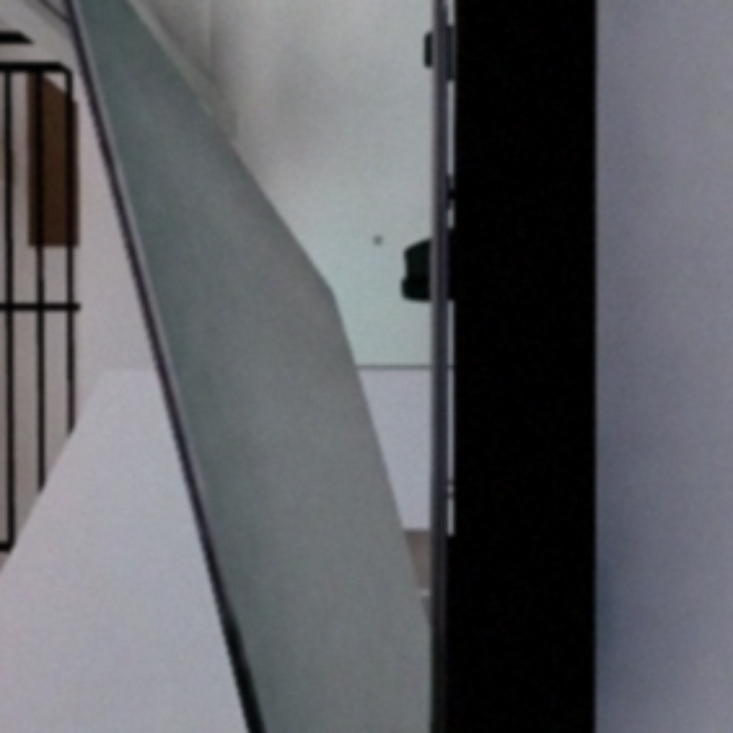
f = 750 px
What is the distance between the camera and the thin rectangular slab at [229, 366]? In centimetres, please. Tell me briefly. I'd say 10.8 centimeters.
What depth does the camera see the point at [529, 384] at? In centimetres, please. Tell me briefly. Its depth is about 11.7 centimeters.
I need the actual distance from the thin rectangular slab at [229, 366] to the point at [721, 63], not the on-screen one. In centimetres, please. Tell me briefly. About 11.6 centimeters.
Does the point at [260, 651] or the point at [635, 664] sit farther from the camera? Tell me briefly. The more distant is the point at [635, 664].
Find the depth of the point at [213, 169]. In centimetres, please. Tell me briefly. Roughly 13.8 centimeters from the viewpoint.
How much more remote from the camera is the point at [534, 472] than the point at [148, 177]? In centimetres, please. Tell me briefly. 2.0 centimeters, approximately.
